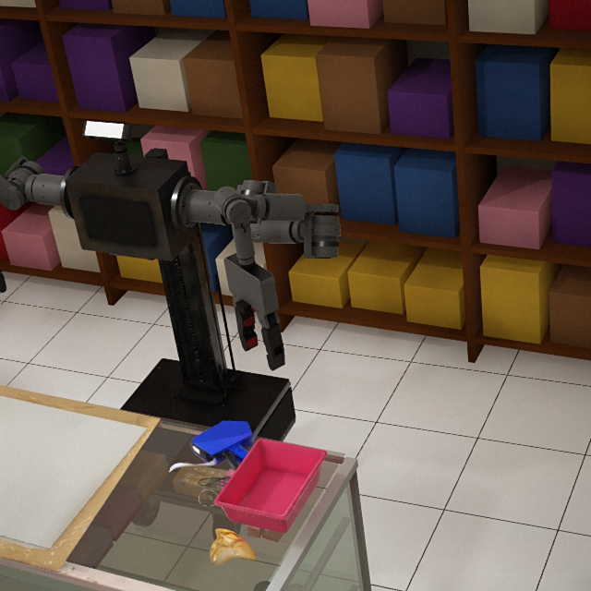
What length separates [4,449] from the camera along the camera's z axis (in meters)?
3.451

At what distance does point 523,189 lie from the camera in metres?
4.748

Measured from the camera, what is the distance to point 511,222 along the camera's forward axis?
183.69 inches

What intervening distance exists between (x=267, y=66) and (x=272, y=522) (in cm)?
227.5

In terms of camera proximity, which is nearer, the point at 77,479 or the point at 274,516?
the point at 274,516

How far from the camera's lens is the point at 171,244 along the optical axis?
3.725 meters

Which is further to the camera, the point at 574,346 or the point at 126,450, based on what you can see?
the point at 574,346

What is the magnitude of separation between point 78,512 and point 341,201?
2151mm

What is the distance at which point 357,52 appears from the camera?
4589 mm

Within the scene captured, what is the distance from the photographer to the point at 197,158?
17.031 feet

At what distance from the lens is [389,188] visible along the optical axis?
4.875m

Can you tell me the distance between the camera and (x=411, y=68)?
474.1 cm

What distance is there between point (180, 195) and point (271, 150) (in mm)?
1457

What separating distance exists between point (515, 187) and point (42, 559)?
2456 mm

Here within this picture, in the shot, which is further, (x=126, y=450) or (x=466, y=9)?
(x=466, y=9)

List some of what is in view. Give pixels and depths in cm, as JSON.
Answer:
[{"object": "pink plastic basket", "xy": [284, 488], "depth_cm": 318.3}, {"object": "blue price label gun", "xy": [234, 435], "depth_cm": 332.2}]

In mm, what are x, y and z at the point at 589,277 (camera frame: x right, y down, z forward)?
(1119, -69, 4825)

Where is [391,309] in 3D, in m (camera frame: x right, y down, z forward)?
(0.395, 0.059, 5.191)
